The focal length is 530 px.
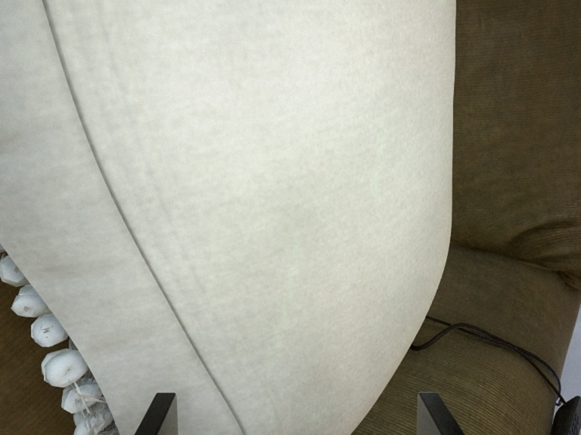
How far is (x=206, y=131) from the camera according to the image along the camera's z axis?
0.726 feet

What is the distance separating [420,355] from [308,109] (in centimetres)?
46.1

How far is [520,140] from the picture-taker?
66.4 centimetres

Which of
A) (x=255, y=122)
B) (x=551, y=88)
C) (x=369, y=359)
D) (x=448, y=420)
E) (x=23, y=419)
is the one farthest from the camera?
(x=551, y=88)

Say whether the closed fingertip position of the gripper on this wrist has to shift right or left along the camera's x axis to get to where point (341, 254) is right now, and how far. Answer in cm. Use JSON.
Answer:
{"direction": "right", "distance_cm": 2.6}

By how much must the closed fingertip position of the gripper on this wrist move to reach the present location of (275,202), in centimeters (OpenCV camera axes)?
(-1.0, -7.8, 4.9)

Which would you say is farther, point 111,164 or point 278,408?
point 278,408

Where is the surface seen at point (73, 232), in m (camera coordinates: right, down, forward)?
(-0.088, 0.006, 0.214)

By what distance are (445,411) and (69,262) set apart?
15.7cm

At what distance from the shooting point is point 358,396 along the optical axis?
353 mm

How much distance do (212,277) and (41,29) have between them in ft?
0.407

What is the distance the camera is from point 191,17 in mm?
205

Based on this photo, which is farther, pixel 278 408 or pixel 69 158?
pixel 278 408

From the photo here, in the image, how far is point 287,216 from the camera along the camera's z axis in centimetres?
26.0

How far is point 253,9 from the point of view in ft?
0.719

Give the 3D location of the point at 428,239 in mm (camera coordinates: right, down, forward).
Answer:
(99, 15, 379)

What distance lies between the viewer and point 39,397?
29.4 centimetres

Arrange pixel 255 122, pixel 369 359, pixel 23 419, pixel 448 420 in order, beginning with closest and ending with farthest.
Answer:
pixel 448 420
pixel 255 122
pixel 23 419
pixel 369 359

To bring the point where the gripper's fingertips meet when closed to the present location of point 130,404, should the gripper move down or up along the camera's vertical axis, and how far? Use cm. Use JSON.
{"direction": "down", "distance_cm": 2.1}

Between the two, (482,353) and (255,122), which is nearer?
(255,122)

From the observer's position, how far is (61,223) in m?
0.210

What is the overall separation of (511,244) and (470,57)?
0.925 ft

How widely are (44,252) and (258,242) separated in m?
0.094

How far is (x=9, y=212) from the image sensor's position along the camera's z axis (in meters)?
0.204

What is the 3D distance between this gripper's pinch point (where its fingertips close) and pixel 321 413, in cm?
13.7

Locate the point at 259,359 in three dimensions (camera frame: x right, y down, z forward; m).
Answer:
(-0.016, 0.076, 0.281)

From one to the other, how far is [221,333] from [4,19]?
162 mm
